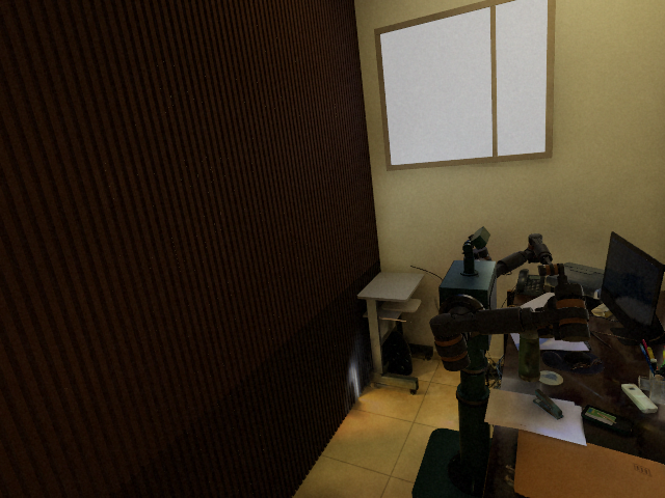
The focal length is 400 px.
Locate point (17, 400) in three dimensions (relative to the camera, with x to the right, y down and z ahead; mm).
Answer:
(-803, 388, 1014)

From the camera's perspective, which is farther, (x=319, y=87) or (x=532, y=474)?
(x=319, y=87)

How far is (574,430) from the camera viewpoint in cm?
138.6

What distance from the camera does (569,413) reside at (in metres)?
1.464

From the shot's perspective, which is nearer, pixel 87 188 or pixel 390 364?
pixel 87 188

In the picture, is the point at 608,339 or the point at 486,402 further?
the point at 608,339

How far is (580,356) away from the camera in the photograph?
1.739 metres

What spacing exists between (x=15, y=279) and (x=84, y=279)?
176 millimetres

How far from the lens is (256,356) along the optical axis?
6.065ft

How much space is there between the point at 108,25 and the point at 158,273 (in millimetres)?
788

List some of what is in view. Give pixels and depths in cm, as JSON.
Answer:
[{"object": "black desktop monitor", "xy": [628, 302], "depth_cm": 180.4}, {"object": "black bag", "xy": [403, 361], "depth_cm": 296.5}, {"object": "green water bottle", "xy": [529, 360], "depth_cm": 159.7}, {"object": "black container", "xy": [621, 426], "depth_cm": 137.2}, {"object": "black desk phone", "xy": [530, 287], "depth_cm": 245.9}]

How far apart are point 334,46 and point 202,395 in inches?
82.85

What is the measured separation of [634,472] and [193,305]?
1536mm

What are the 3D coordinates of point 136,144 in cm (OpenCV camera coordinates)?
(-64.5, -34.4, 131.2)

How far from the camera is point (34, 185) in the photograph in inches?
41.51

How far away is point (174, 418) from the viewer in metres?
1.445

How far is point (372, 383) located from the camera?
9.688 ft

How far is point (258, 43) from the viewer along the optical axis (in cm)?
182.1
